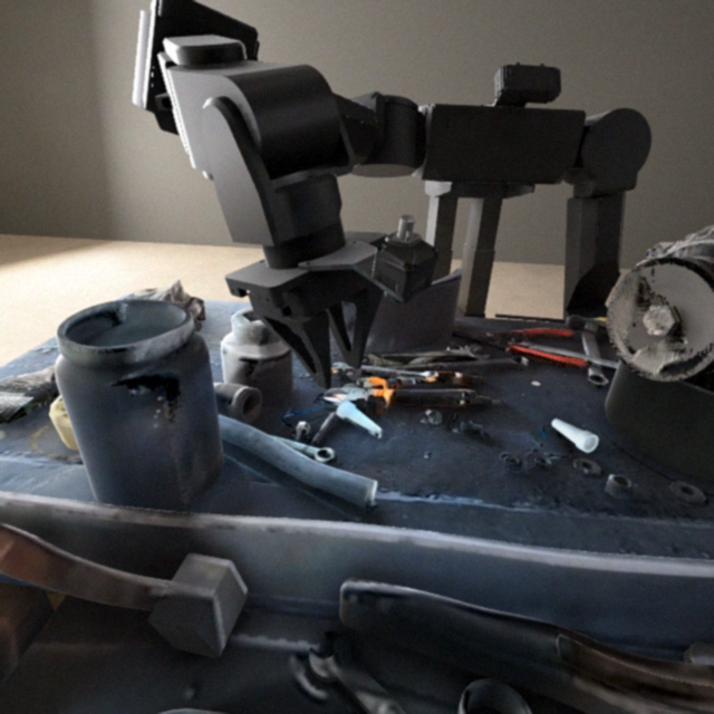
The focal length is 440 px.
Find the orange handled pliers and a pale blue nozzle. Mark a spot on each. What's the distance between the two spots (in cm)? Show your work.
Orange handled pliers: at (368, 398), depth ~ 38.7 cm
Pale blue nozzle: at (374, 430), depth ~ 35.7 cm
Offset across the image ~ 2.3 cm
Depth offset = 38.7 - 35.7 = 3.0 cm
Total distance = sqrt(offset across the image**2 + depth offset**2) = sqrt(2.3**2 + 3.0**2) = 3.8 cm
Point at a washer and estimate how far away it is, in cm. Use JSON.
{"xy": [696, 499], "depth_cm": 30.5}
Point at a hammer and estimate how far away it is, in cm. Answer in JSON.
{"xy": [200, 623], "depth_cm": 18.6}
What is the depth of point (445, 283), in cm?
50.6
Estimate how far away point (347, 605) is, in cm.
19.7
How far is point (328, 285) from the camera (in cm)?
28.1
